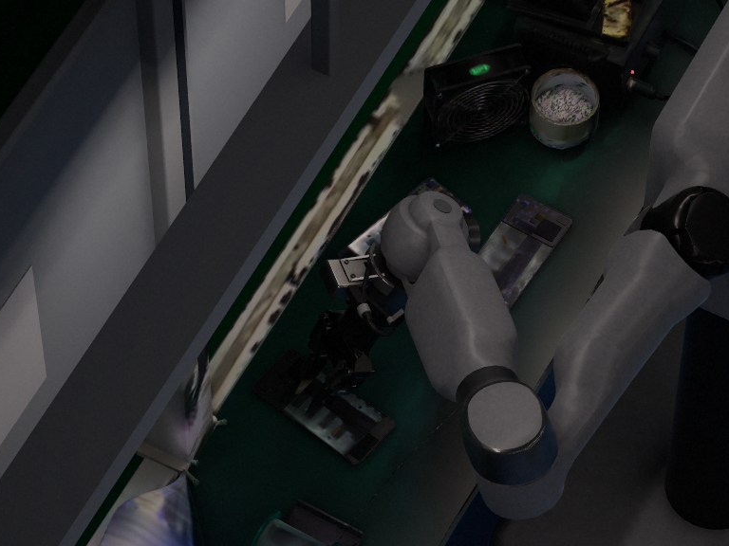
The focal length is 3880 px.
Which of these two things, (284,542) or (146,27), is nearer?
(146,27)

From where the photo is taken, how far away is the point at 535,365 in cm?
452.4

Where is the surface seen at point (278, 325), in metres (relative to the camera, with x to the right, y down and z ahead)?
(-0.101, 0.062, 4.553)

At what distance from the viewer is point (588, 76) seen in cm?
468.8

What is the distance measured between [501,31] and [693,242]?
723 millimetres

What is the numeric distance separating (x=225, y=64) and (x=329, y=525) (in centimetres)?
63.6

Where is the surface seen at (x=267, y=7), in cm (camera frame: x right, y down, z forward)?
(-10.2, -28.0, 408.0)

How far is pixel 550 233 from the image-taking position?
461.5cm

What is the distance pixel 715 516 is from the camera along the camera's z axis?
495.0cm

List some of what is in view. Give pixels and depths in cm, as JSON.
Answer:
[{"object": "yellowish rectangular block", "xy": [612, 27], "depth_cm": 465.2}, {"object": "black fan", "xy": [479, 100], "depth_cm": 463.1}, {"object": "round container", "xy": [576, 108], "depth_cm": 467.7}]

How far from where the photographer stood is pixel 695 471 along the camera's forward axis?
4876 mm

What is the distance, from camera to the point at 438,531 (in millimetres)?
4406

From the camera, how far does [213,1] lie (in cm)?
391.3

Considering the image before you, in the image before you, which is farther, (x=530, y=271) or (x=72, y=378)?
(x=530, y=271)

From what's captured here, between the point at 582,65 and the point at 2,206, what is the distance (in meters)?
1.242

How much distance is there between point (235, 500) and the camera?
4427 mm

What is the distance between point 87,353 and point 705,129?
3.106ft

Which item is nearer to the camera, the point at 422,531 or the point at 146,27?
the point at 146,27
